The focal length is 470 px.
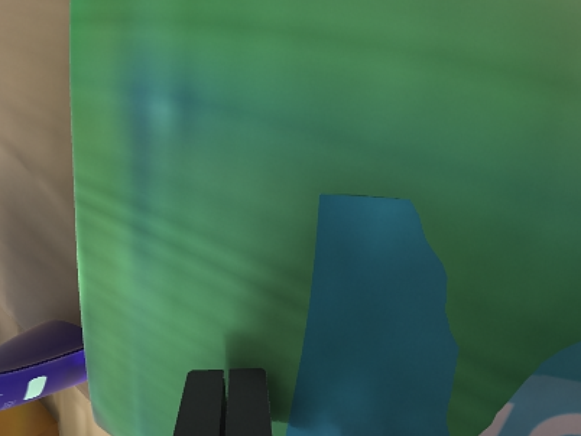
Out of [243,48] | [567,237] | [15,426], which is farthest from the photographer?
[15,426]

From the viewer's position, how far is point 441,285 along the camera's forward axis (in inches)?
2.44

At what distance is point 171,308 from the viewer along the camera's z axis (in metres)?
0.101

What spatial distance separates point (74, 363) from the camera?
0.558ft

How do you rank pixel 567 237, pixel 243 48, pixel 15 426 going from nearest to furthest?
pixel 567 237, pixel 243 48, pixel 15 426

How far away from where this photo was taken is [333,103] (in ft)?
0.215

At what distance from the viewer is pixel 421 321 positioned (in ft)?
0.213

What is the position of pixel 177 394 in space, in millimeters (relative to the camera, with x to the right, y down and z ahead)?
(-29, 45, 111)

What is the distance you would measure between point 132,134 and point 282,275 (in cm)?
4.2

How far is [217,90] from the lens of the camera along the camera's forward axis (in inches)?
2.99

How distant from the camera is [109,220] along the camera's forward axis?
0.104 m

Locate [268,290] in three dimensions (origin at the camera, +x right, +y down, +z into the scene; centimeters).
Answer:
(-0.4, 1.3, 8.3)

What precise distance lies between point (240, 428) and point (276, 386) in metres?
0.017

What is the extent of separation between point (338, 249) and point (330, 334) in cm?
1.6

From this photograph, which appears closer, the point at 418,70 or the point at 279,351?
the point at 418,70

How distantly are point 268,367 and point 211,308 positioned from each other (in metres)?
0.017

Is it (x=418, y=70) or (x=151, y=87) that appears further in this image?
(x=151, y=87)

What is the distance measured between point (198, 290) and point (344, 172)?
0.043 meters

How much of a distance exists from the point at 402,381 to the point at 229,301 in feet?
0.124

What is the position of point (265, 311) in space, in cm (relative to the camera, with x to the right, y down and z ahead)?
(-0.5, 1.7, 8.5)

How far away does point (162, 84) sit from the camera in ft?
0.269

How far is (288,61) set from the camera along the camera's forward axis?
0.067m

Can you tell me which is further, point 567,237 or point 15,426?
point 15,426
